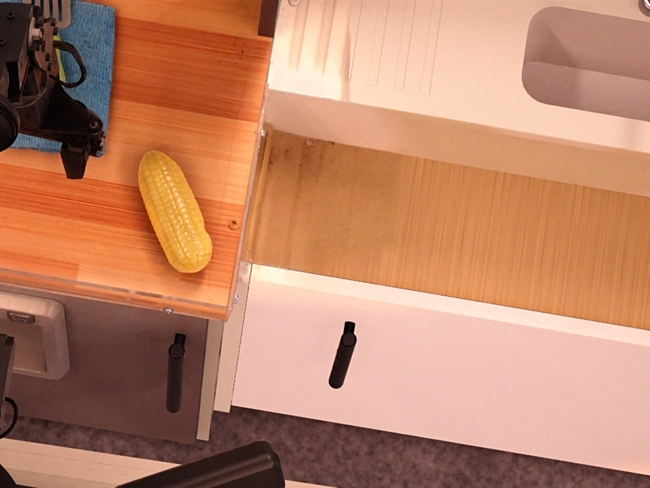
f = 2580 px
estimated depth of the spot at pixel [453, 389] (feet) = 6.8
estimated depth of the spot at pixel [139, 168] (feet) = 5.7
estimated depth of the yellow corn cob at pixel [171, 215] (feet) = 5.7
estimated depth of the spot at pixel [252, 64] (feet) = 5.9
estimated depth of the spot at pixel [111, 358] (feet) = 6.5
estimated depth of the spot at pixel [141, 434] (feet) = 7.3
